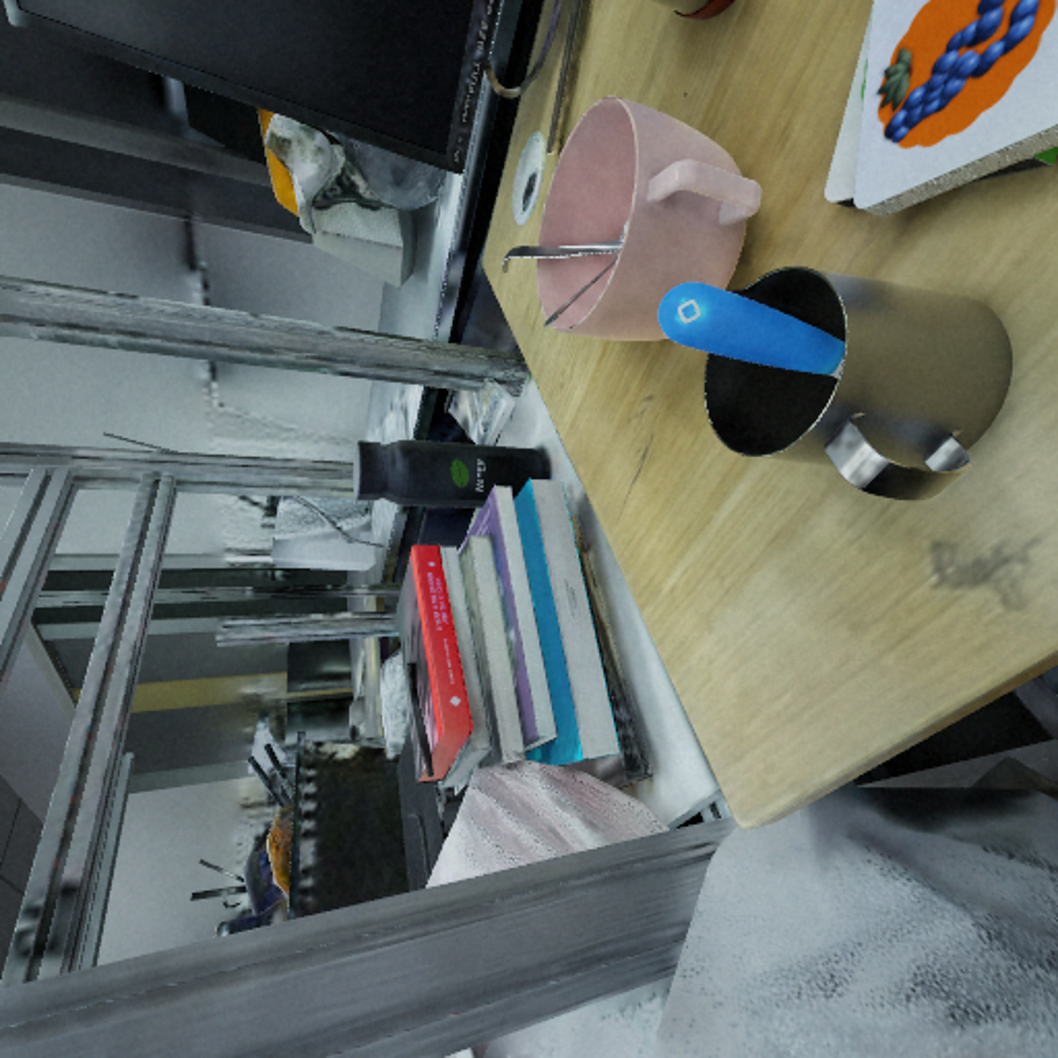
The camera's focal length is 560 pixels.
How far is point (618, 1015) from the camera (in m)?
0.383
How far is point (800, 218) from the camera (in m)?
0.299
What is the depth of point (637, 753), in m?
0.501
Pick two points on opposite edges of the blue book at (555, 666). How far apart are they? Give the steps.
Actual size ≈ 27.6 cm
Opposite edges: (520, 491), (575, 762)
Size in pixels = √((575 - 520)² + (762 - 491)²) = 277 px
